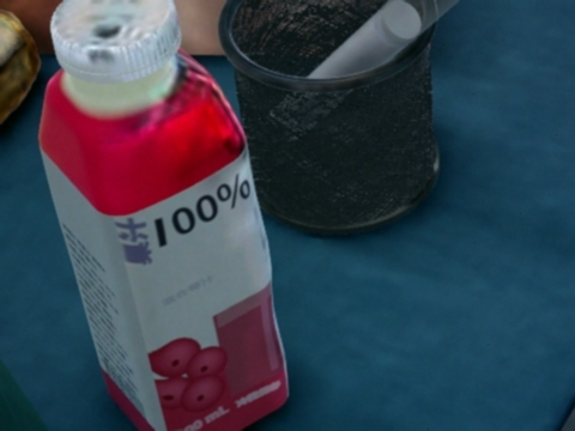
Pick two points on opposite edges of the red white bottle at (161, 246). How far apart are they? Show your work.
Real span ≈ 7.1 cm
Opposite edges: (73, 265), (263, 225)
Apparent span = √((263 - 73)² + (265 - 225)²) = 194 px
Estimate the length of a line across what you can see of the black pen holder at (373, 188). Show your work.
Real span ≈ 8.1 cm
Opposite edges: (240, 117), (432, 116)
Apparent span = √((432 - 240)² + (117 - 116)²) = 192 px
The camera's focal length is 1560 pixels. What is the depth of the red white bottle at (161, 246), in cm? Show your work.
Distance = focal length · real span / apparent span = 1560 · 7.1 / 194 = 57.1 cm
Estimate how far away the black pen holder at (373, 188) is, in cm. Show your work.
Distance = focal length · real span / apparent span = 1560 · 8.1 / 192 = 65.8 cm
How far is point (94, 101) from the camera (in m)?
0.485
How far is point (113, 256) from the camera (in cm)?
50.8
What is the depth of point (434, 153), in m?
0.694
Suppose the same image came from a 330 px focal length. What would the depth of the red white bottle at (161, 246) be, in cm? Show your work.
Distance = focal length · real span / apparent span = 330 · 7.1 / 194 = 12.1 cm
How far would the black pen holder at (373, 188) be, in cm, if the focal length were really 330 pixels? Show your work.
Distance = focal length · real span / apparent span = 330 · 8.1 / 192 = 13.9 cm
